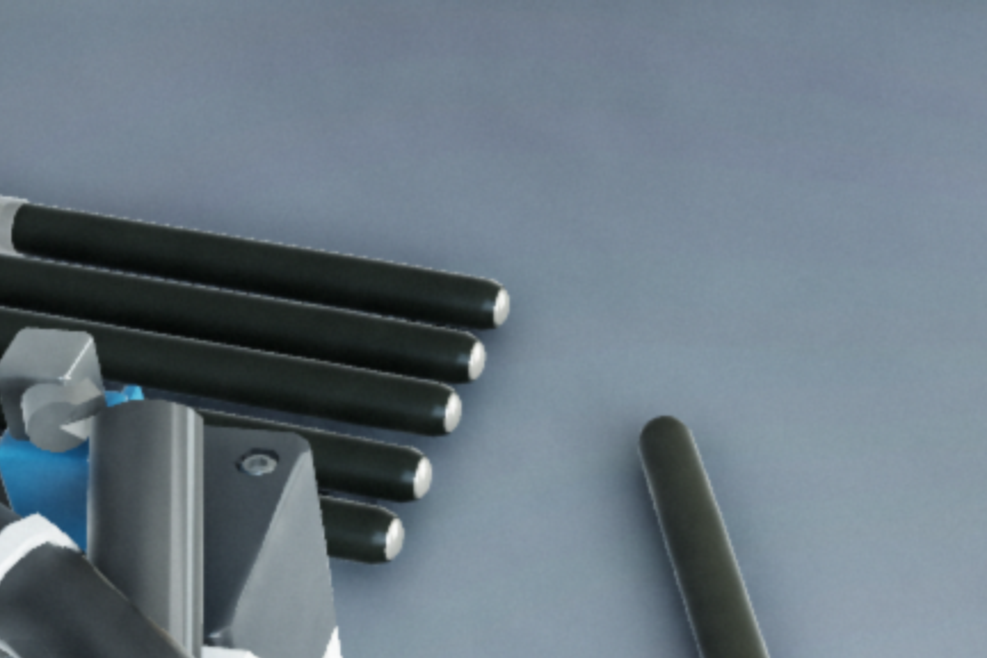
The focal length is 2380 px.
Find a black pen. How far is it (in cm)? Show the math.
Pixel: (672, 446)
Edges: (694, 634), (753, 615)
Apparent size = √((753 − 694)² + (634 − 615)²) = 62 px
True size ≈ 1.0 cm
Depth = focal length × true size / apparent size = 2380 × 1.0 / 62 = 38.4 cm
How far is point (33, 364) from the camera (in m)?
0.20
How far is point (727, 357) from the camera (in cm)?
45.7
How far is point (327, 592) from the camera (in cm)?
23.8
